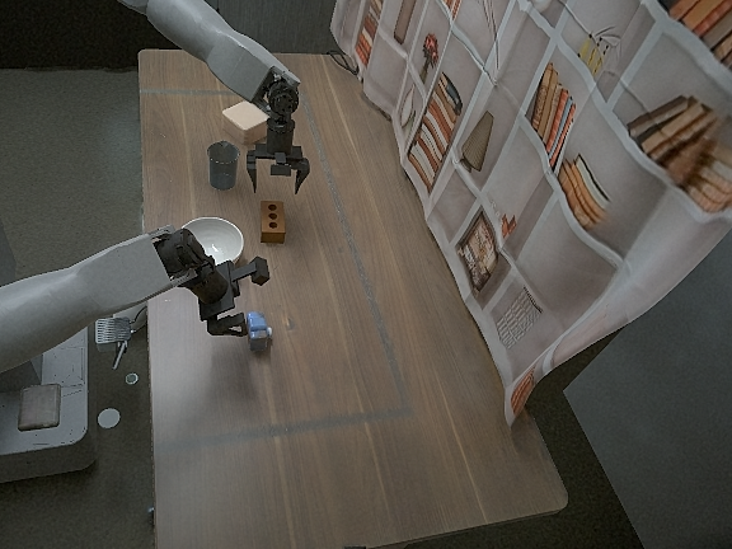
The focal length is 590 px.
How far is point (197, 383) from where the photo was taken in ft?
3.620

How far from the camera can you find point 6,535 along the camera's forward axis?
1.619 m

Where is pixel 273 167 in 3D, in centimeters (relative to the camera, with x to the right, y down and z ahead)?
(-18.7, -21.8, 118.7)

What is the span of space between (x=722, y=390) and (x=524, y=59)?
1182 mm

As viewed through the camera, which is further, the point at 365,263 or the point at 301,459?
the point at 365,263

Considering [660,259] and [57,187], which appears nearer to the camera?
[660,259]

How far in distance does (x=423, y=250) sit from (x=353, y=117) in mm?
521

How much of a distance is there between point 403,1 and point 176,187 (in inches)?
30.01

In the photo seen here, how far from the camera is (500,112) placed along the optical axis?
1.179m

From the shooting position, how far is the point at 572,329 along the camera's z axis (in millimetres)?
1022

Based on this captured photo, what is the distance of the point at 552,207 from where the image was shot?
103.0 cm

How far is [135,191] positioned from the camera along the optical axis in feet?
8.309

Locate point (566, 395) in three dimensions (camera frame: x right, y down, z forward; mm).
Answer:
(766, 467, 2327)

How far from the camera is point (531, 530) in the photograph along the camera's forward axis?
1.968 m

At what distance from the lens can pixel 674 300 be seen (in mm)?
1842

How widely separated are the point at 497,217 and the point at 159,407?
75.6 cm

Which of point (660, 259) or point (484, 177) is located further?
point (484, 177)
